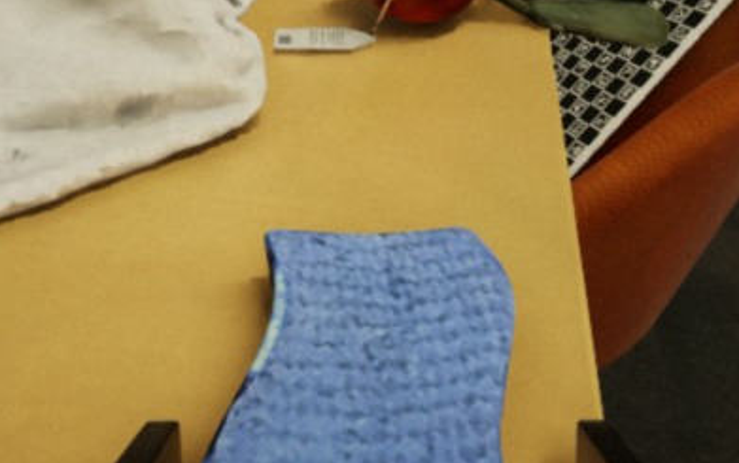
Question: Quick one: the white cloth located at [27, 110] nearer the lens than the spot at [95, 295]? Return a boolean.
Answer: false

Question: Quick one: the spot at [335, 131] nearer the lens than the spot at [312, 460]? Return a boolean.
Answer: false

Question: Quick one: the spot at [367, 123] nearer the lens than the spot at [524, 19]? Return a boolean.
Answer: true

